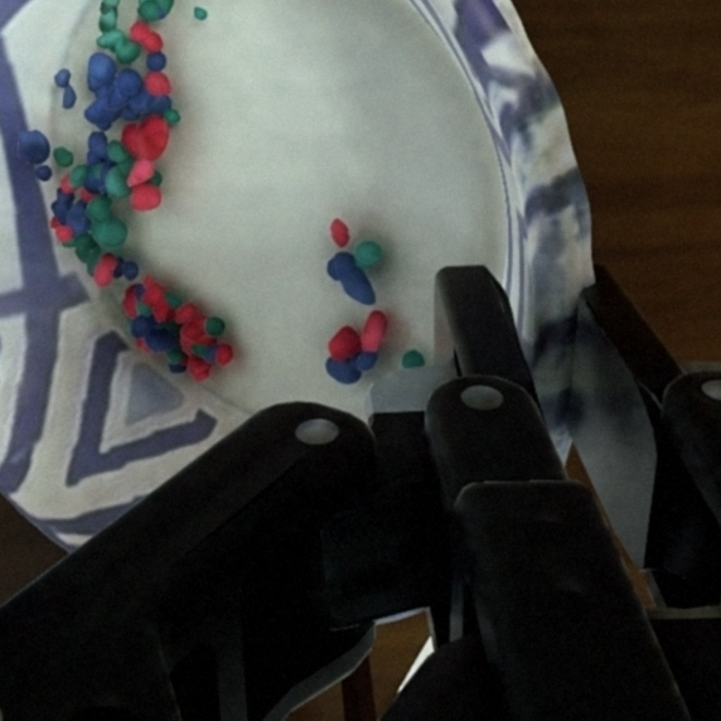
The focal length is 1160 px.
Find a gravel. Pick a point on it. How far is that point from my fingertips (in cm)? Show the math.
Where the fingertips would meet: at (516, 323), depth ~ 17.1 cm
Gravel: at (156, 103), depth ~ 22.6 cm
Forward = object depth - fingertip depth = 22.6 - 17.1 = 5.5 cm
Right of the fingertips ~ -5.8 cm
Down from the fingertips ~ -3.9 cm
Distance = sqrt(forward**2 + right**2 + down**2) = sqrt(5.5**2 + (-5.8)**2 + (-3.9)**2) = 8.9 cm
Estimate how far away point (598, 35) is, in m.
0.32
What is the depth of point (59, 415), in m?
0.25
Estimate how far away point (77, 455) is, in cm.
24.4
